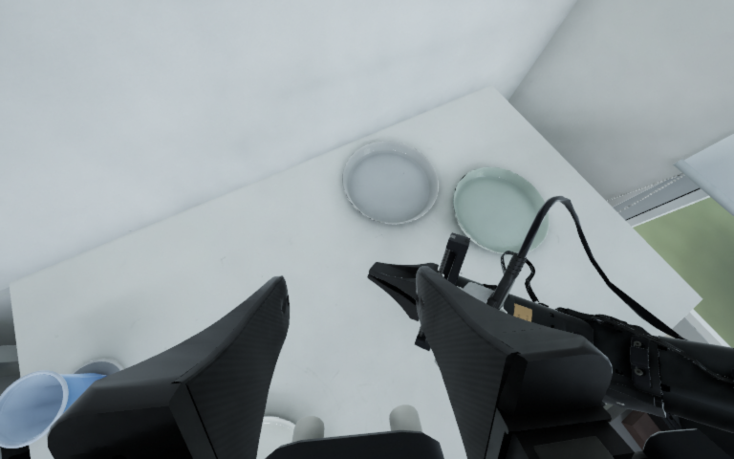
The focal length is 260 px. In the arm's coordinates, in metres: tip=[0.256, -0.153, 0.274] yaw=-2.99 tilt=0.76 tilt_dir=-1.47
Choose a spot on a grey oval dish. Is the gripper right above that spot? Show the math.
Grey oval dish: pixel (403, 182)
Where the gripper would land: (347, 322)
Error right in the picture ≈ 0.125 m
Error up in the picture ≈ 0.255 m
Picture right, in the arm's axes = (cos(yaw), sin(yaw)) = (cos(-2.99), sin(-2.99)) = (-0.989, -0.151)
Picture up, in the arm's axes = (-sin(yaw), cos(yaw)) = (0.151, -0.989)
Move = error right * picture right + error up * picture up = 0.125 * (-0.989, -0.151) + 0.255 * (0.151, -0.989) = (-0.085, -0.271) m
New position = tip + move = (0.256, -0.153) + (-0.085, -0.271) = (0.171, -0.424) m
Length of the move = sqrt((-0.085)^2 + (-0.271)^2) = 0.284 m
Lined up (within 0.02 m)? 0.284 >= 0.02, so no
